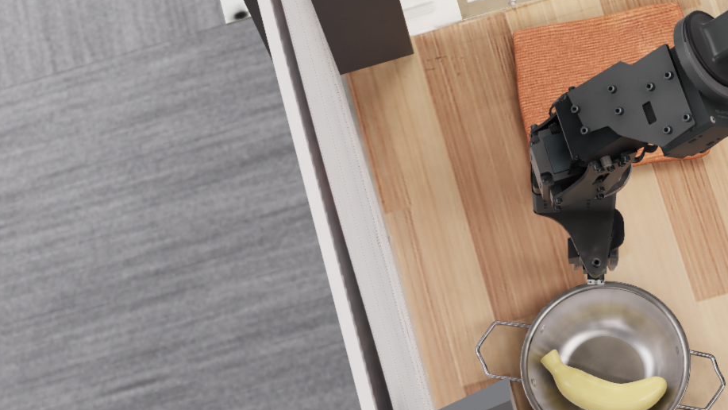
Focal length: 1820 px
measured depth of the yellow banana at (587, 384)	3.5 ft
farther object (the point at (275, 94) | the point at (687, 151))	the point at (275, 94)
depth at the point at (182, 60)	6.1 ft
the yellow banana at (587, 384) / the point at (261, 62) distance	2.8 ft
